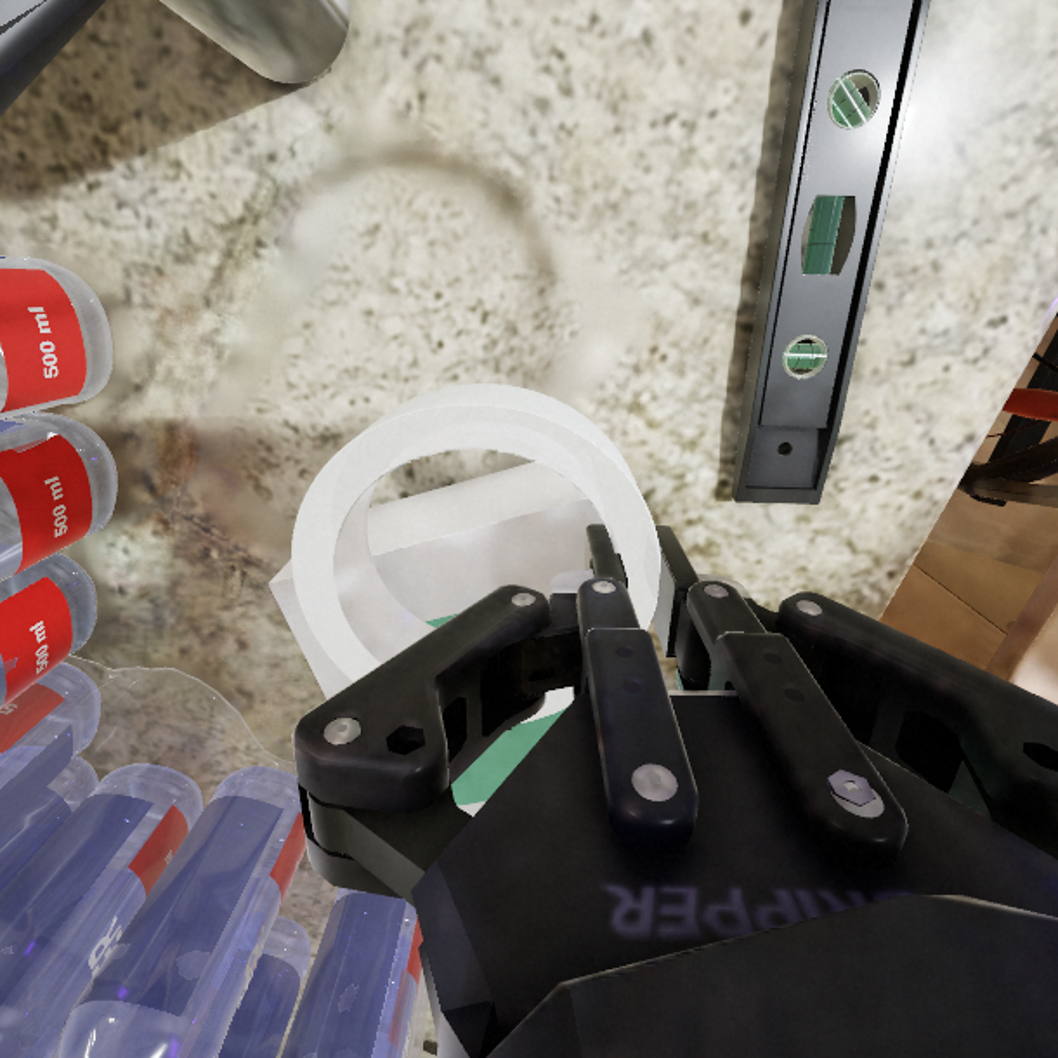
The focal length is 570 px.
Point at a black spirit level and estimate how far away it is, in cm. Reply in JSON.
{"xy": [840, 162], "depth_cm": 21.7}
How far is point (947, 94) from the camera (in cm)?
22.1
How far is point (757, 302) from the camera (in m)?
0.25
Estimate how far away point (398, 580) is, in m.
0.22
